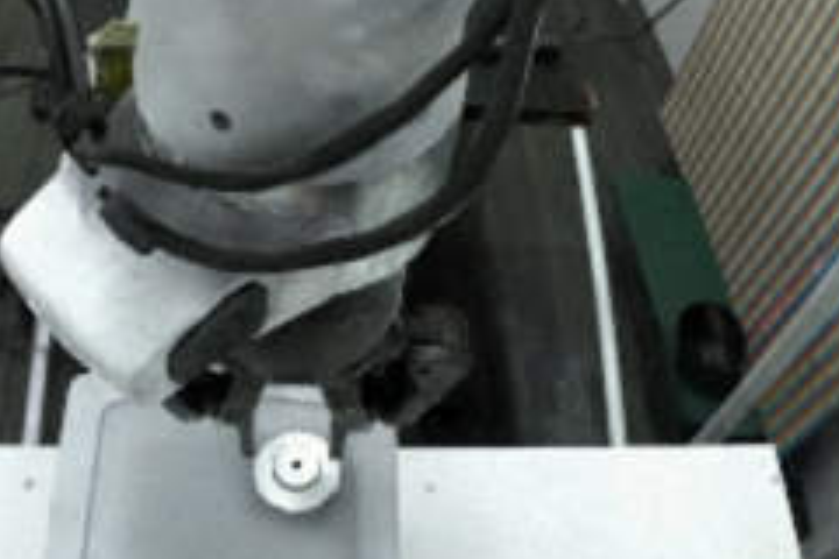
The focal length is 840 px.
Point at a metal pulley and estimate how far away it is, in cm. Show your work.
Location: (302, 480)
Endpoints: (251, 473), (339, 473)
Size in the image = 339 - 251 = 88 px
Actual size ≈ 4.4 cm
Distance = focal length * actual size / size in the image = 840 * 4.4 / 88 = 42.0 cm
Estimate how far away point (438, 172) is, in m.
0.213
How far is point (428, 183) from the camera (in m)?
0.210
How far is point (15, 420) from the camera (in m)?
1.509
